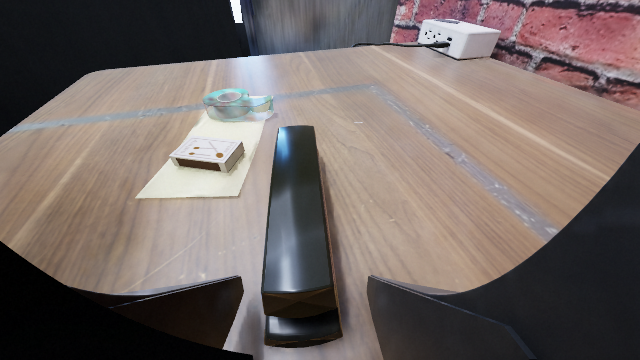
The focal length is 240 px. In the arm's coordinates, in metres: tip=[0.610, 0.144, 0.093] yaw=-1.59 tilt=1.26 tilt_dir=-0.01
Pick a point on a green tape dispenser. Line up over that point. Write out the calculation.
Green tape dispenser: pixel (234, 110)
Where the gripper would land: (305, 286)
Offset right in the picture ≈ -0.091 m
Offset up in the picture ≈ 0.198 m
Picture right, in the arm's axes = (cos(yaw), sin(yaw)) = (cos(-1.59), sin(-1.59)) = (-0.019, -1.000)
Picture up, in the arm's axes = (-sin(yaw), cos(yaw)) = (1.000, -0.019)
Move = offset right × picture right + offset up × picture up = -0.091 × (-0.019, -1.000) + 0.198 × (1.000, -0.019) = (0.200, 0.087) m
New position = tip + move = (0.610, 0.144) + (0.200, 0.087) = (0.810, 0.231) m
Length of the move = √(0.200² + 0.087²) = 0.218 m
Lined up before the move (within 0.02 m)? 0.218 ≥ 0.02, so no
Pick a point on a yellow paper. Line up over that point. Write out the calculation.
Yellow paper: pixel (233, 182)
Where the gripper would land: (305, 286)
Offset right in the picture ≈ -0.067 m
Offset up in the picture ≈ 0.094 m
Picture right, in the arm's axes = (cos(yaw), sin(yaw)) = (cos(-1.59), sin(-1.59)) = (-0.019, -1.000)
Picture up, in the arm's axes = (-sin(yaw), cos(yaw)) = (1.000, -0.019)
Move = offset right × picture right + offset up × picture up = -0.067 × (-0.019, -1.000) + 0.094 × (1.000, -0.019) = (0.095, 0.065) m
New position = tip + move = (0.610, 0.144) + (0.095, 0.065) = (0.705, 0.209) m
Length of the move = √(0.095² + 0.065²) = 0.115 m
Lined up before the move (within 0.02 m)? 0.115 ≥ 0.02, so no
